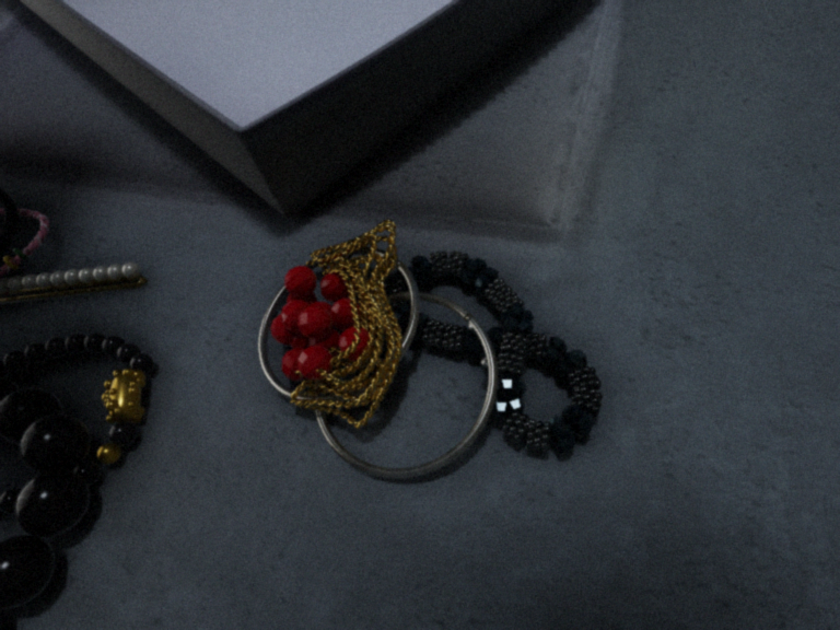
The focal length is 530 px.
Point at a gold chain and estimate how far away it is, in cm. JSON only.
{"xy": [319, 342], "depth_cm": 14.0}
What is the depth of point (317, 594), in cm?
12.0
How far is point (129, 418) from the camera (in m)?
0.144
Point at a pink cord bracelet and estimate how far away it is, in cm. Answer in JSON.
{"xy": [23, 255], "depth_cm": 17.5}
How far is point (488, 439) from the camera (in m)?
0.135
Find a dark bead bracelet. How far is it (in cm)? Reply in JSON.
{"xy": [518, 343], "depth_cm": 13.5}
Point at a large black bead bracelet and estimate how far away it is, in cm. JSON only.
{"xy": [58, 510], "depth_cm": 12.5}
